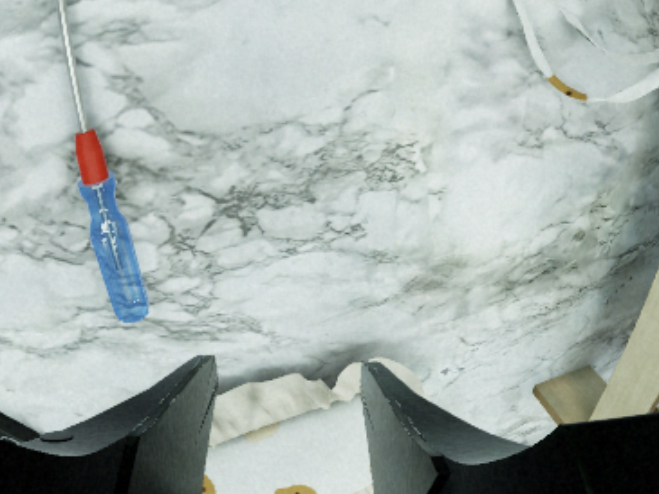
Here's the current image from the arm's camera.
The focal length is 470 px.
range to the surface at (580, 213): 34.7 cm
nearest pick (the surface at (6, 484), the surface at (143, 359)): The surface at (6, 484)
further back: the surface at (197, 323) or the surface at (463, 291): The surface at (463, 291)
